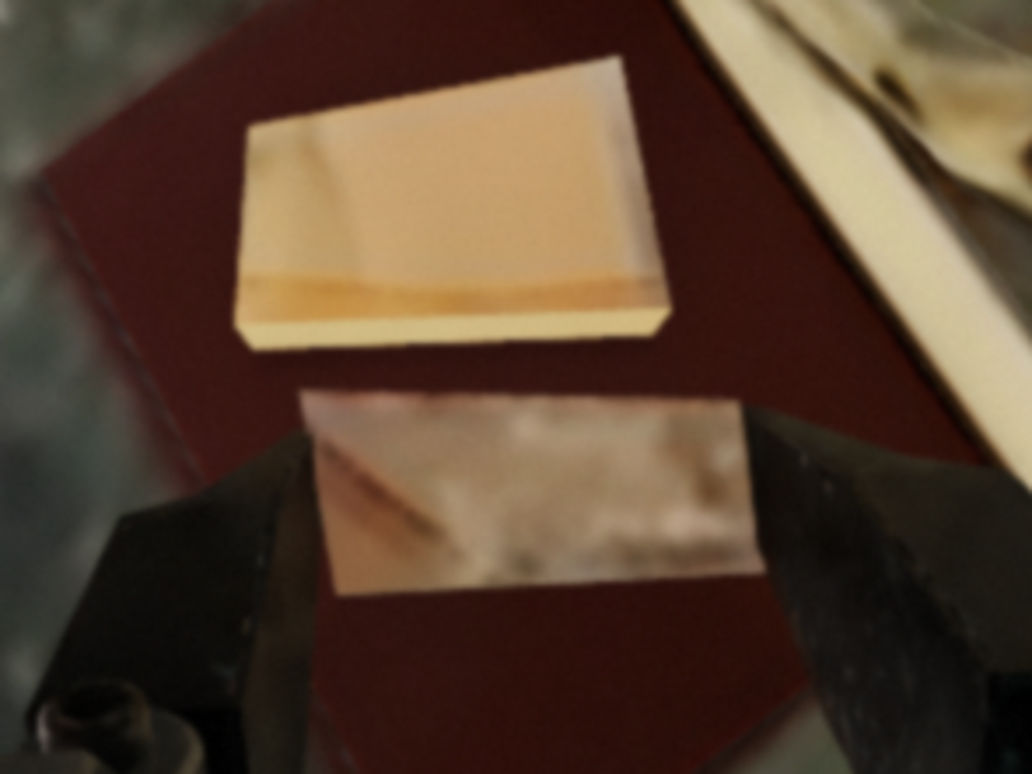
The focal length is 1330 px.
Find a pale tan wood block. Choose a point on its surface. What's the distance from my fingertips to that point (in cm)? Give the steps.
Where the fingertips would meet: pixel (523, 444), depth ≈ 13.1 cm
Pale tan wood block: pixel (543, 173), depth ≈ 16.2 cm
Forward = object depth − fingertip depth = 16.2 − 13.1 = 3.1 cm
Right of the fingertips ≈ 0.6 cm
Down from the fingertips ≈ -3.1 cm
Total distance = √(forward² + right² + down²) = √(3.1² + 0.6² + (-3.1)²) = 4.4 cm
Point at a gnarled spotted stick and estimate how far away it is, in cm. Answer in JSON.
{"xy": [1023, 127], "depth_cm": 16.0}
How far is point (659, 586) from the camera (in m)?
0.170
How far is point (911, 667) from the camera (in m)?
0.082
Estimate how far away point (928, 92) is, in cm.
16.2
